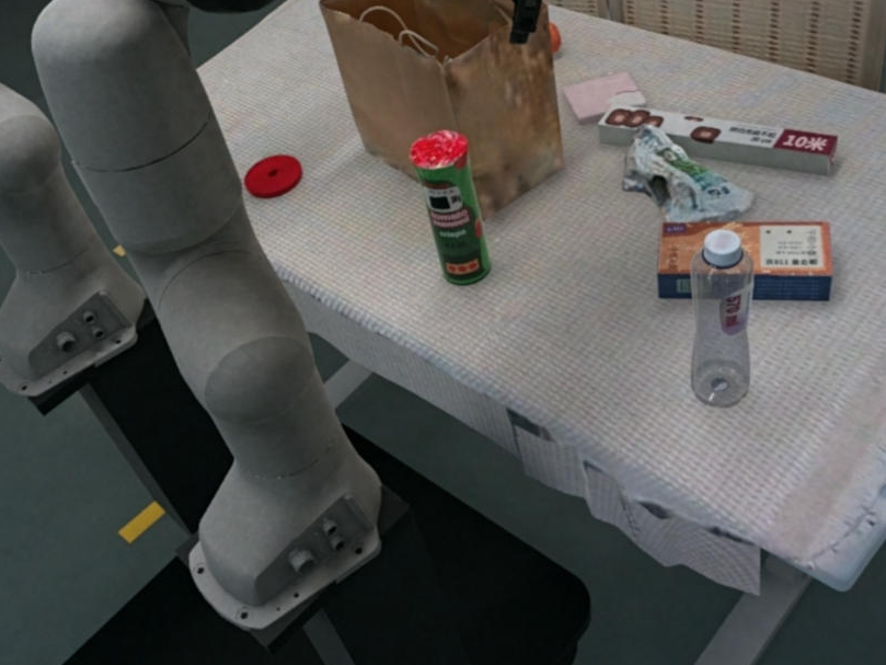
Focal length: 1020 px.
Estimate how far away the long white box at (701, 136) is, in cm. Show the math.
Actual size ~ 32.4 cm
Opposite edges: (598, 122), (835, 156)
Size in pixels = sqrt((835 - 598)**2 + (156 - 122)**2) = 239 px
Depth = focal length * actual size / size in pixels = 1020 * 32.4 / 239 = 138.3 cm
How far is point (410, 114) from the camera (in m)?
1.402
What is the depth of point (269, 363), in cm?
79.8
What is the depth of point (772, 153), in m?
1.369
